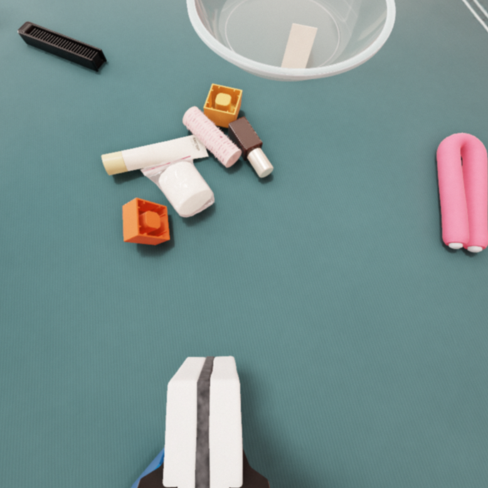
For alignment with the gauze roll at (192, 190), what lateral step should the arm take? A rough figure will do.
Left 2 cm
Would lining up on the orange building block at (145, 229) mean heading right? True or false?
False
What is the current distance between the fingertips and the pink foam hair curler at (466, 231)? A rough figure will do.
25 cm
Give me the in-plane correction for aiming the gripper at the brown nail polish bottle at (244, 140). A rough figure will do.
Right 3 cm, up 18 cm
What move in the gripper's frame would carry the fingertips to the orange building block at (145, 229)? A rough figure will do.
Left 6 cm, up 9 cm, forward 8 cm
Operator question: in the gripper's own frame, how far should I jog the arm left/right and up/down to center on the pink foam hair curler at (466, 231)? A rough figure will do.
Right 22 cm, up 9 cm
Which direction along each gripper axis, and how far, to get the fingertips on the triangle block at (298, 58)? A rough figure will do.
Right 9 cm, up 29 cm, forward 14 cm
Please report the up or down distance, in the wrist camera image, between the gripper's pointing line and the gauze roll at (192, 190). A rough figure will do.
Up 12 cm
